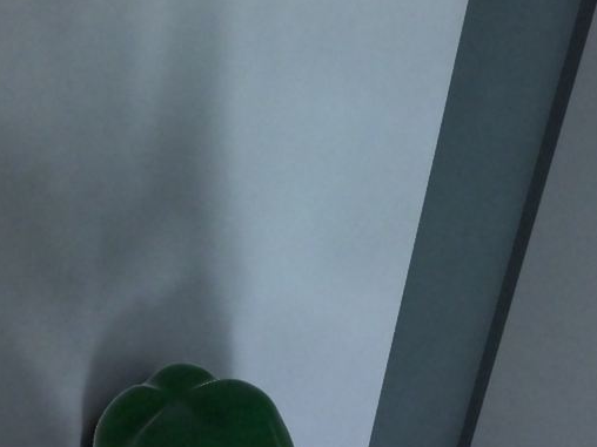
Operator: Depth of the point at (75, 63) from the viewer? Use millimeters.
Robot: The camera is 129 millimeters from the point at (75, 63).
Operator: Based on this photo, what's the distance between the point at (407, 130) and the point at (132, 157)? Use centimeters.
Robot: Roughly 17.1 centimeters.
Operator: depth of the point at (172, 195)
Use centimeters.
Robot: About 16.6 centimeters from the camera.
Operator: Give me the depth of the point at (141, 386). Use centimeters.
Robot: 15.9 centimeters, roughly.
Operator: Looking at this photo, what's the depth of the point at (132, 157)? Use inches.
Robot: The point at (132, 157) sits about 5.9 inches away.
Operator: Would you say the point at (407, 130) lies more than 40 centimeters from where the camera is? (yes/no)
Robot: no
